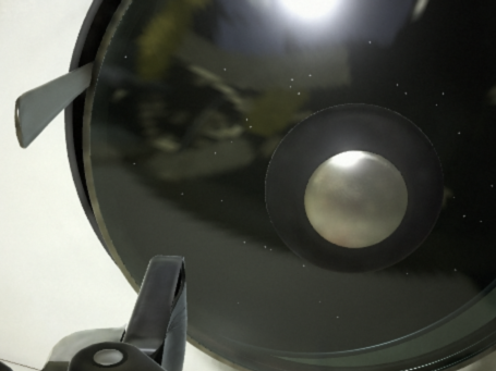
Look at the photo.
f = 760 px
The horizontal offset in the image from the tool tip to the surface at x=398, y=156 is 1.4 cm to the right.
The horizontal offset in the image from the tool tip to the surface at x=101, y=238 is 8.5 cm to the left.
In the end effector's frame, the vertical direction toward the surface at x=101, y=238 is down.
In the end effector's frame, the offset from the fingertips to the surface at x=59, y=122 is 12.8 cm to the left, 2.1 cm down and 22.5 cm forward.
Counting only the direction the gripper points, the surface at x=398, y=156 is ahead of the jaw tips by 5.7 cm.
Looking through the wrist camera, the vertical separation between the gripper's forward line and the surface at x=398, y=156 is 1.2 cm up.
